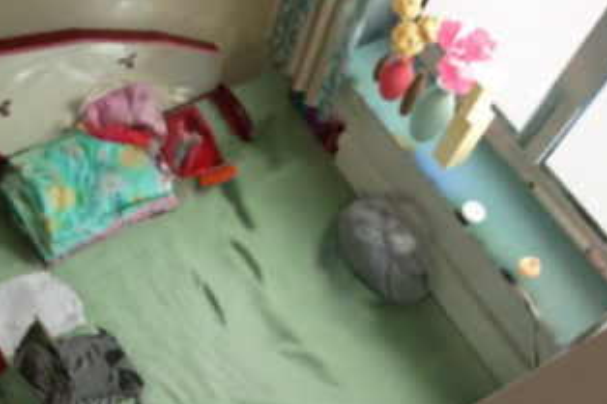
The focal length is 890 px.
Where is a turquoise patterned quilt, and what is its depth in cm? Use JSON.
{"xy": [72, 182], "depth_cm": 294.6}
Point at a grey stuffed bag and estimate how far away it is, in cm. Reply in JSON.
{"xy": [374, 248], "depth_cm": 300.7}
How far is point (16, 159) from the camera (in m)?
2.941
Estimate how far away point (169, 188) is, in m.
3.022
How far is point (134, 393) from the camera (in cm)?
281.0
